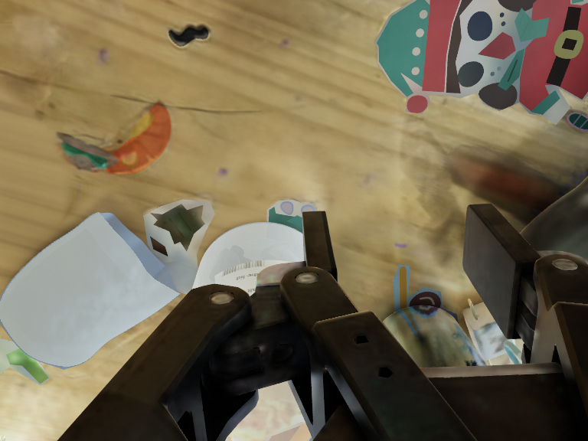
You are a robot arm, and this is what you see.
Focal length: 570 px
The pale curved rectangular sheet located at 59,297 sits 14.1 inches from the camera.
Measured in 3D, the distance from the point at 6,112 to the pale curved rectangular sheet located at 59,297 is 4.5 inches.
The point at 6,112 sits 12.7 inches from the camera.
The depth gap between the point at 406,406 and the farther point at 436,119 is 10.4 inches.
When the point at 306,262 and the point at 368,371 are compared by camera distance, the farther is the point at 306,262.
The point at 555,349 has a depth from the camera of 4.0 inches.
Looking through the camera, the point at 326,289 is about 4.6 inches away.
